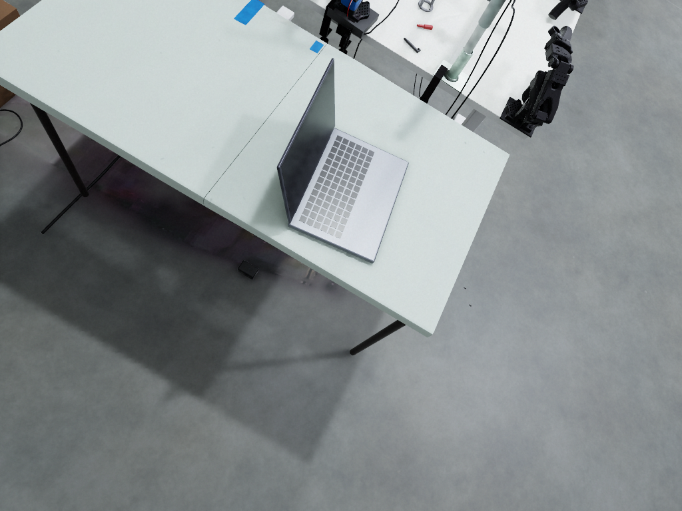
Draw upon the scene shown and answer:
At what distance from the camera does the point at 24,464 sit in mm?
1386

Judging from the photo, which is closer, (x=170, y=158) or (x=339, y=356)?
(x=170, y=158)

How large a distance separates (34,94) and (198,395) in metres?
1.020

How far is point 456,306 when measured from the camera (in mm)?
1940

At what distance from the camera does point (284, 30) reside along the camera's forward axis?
4.187 ft

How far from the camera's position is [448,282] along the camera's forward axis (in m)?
1.118

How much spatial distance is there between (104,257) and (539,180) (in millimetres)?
2002

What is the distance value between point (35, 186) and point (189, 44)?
0.938 metres

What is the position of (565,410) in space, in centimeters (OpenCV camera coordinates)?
(92.8, 63.9, 189.3)

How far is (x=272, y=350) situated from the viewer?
168.7 cm

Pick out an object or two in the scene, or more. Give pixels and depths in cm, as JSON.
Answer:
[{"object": "laptop", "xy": [355, 210], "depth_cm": 110.9}]

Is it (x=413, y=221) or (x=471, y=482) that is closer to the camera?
(x=413, y=221)

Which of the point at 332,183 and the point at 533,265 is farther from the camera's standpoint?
the point at 533,265

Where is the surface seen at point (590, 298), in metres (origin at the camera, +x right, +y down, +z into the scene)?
(1.158, 0.199, 2.128)

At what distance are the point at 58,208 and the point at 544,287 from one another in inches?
79.76

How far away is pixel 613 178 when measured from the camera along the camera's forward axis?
2.448 m

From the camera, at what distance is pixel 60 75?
106.0 cm

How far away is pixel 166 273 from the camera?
5.548 feet
